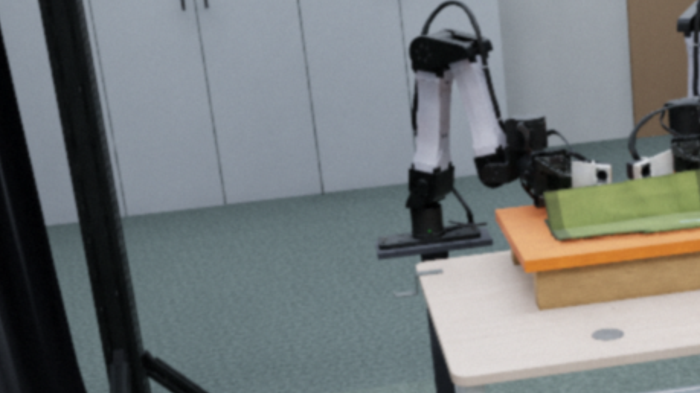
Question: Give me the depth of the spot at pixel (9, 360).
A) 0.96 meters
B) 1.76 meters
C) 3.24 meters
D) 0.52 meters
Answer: C

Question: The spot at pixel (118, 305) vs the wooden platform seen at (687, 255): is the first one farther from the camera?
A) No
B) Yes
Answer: B

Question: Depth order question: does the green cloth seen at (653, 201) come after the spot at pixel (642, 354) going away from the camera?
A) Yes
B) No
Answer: A

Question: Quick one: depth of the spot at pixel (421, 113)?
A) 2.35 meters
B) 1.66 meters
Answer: A

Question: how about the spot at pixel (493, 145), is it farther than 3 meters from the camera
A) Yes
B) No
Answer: B

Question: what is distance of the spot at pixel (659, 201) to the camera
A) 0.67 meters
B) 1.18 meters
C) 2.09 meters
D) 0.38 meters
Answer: C

